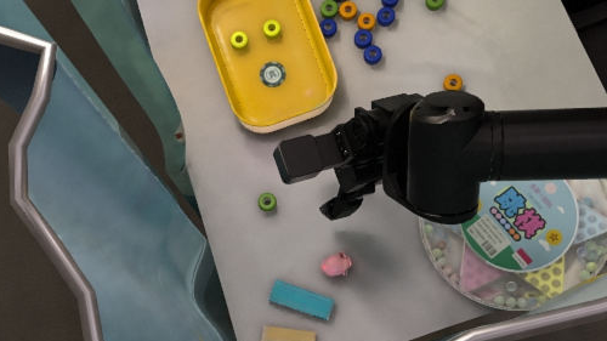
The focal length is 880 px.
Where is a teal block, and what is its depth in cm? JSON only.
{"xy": [282, 290], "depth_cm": 130.2}
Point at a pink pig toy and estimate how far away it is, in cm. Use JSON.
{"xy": [334, 261], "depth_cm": 128.8}
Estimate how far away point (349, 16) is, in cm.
135.7
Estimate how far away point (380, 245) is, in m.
1.311
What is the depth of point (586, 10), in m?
1.769
